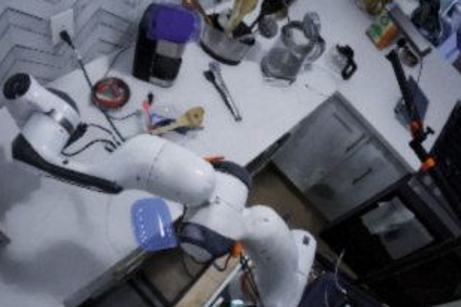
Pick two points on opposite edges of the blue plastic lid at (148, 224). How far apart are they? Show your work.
Real span ≈ 11.9 cm
Opposite edges: (132, 228), (171, 219)
Apparent span = sqrt((171 - 132)^2 + (228 - 219)^2) = 40 px
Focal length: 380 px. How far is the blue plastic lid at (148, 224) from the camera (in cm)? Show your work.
Depth = focal length * real span / apparent span = 380 * 11.9 / 40 = 113.0 cm
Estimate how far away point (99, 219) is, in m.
1.023
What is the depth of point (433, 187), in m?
1.482
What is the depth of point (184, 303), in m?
1.129
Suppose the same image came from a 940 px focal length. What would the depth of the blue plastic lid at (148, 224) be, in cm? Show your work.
Depth = focal length * real span / apparent span = 940 * 11.9 / 40 = 279.6 cm
